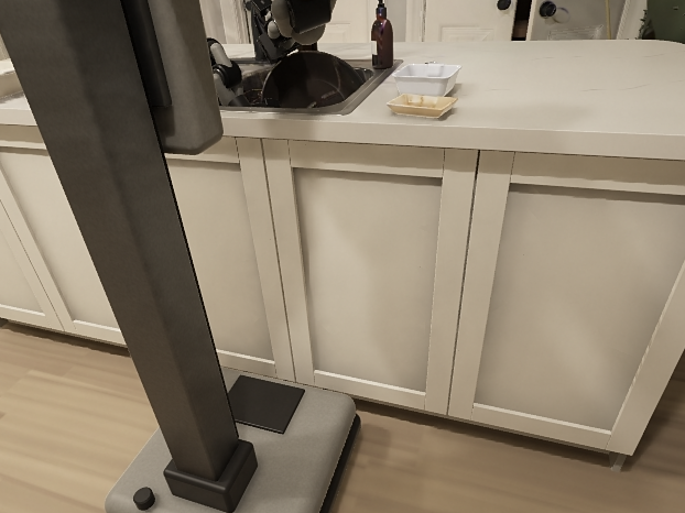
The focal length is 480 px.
Let me know the depth of the amber pump bottle at (382, 62). Answer: About 1272 millimetres
What's the depth of the dirty rectangular beige dish at (422, 104) in this frame? Answer: About 960 millimetres
Given point (673, 306) and point (296, 104), return the one closer to the camera. Answer: Point (673, 306)
point (276, 454) further than 480 millimetres from cam Answer: Yes
